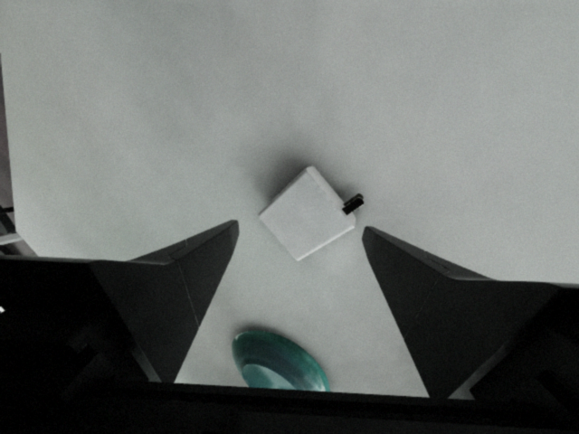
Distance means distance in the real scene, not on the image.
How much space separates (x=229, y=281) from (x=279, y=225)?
6.00 inches

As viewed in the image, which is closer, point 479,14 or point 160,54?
point 479,14

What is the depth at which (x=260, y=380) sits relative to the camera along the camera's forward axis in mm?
268

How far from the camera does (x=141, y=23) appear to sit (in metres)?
0.16

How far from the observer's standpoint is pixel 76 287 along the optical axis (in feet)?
0.12

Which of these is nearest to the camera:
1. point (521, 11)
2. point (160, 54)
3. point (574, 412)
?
point (574, 412)

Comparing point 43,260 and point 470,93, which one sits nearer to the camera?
point 43,260

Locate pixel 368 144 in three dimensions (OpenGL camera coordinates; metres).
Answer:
(0.059, 0.054, -0.128)

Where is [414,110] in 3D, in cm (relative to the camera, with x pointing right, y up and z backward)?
(8.2, 7.0, -11.2)

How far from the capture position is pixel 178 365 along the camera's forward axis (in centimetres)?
6.5

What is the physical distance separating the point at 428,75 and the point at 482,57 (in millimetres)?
24

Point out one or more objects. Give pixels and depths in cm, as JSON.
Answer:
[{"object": "white charger", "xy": [317, 224], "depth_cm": 13.8}]

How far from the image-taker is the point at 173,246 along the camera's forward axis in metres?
0.07

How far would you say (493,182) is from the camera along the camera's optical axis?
111 millimetres

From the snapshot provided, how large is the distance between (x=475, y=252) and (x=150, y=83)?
0.33 metres

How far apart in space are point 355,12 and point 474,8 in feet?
0.20

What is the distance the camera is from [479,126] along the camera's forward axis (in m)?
0.10

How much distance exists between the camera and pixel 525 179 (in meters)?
0.10
